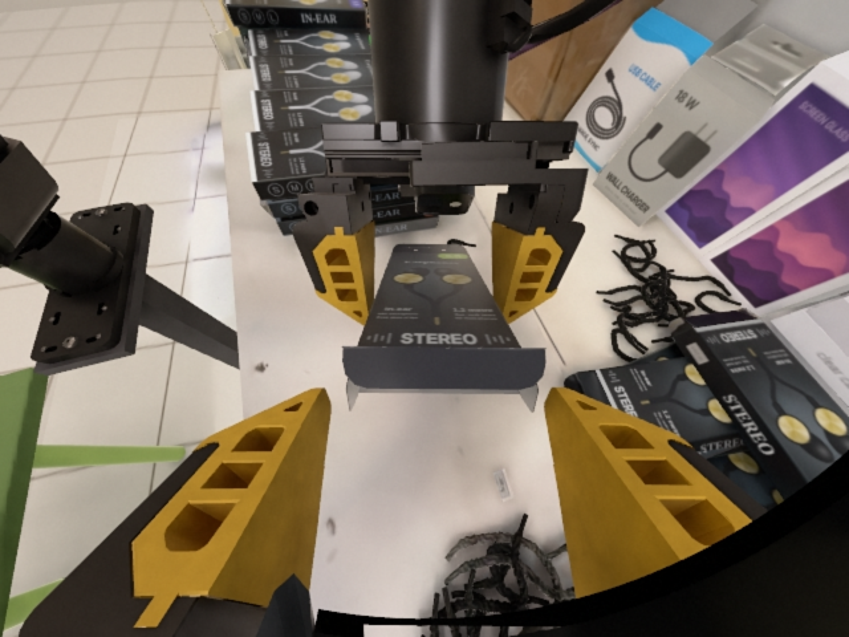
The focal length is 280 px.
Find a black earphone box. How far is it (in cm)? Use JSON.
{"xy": [443, 301], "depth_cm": 16.3}
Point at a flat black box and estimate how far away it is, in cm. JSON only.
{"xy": [731, 361], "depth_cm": 25.8}
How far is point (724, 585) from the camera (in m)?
0.011
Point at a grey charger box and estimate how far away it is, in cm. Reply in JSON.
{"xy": [691, 108], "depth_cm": 30.7}
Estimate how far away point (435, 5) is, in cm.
9.2
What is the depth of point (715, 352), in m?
0.263
